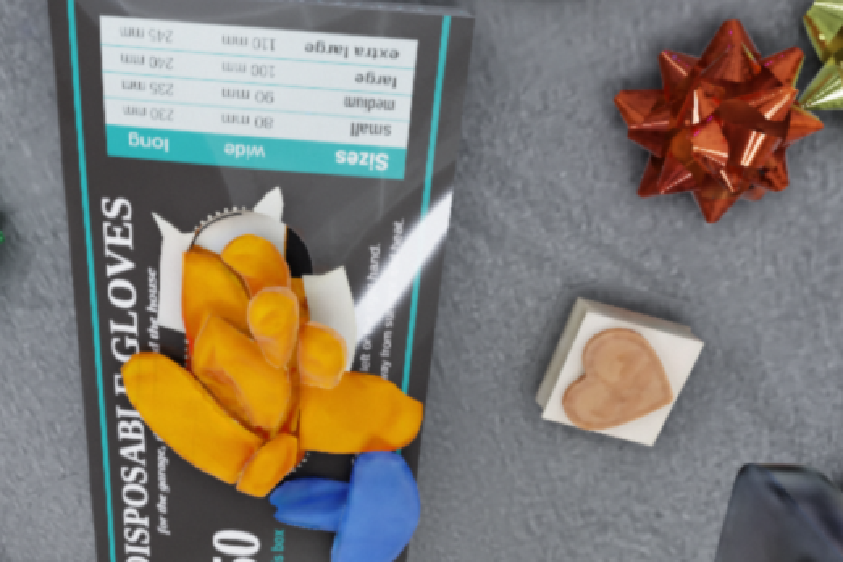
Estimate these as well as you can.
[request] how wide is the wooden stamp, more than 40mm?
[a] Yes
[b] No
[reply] [a]
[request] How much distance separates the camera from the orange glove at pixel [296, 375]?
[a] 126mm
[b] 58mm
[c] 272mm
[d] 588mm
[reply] [c]
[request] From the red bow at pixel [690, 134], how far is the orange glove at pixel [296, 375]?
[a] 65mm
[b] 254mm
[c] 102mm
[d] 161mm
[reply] [d]
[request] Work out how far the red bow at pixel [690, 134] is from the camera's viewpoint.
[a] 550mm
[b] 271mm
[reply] [b]
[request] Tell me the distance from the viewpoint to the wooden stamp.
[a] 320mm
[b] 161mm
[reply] [a]
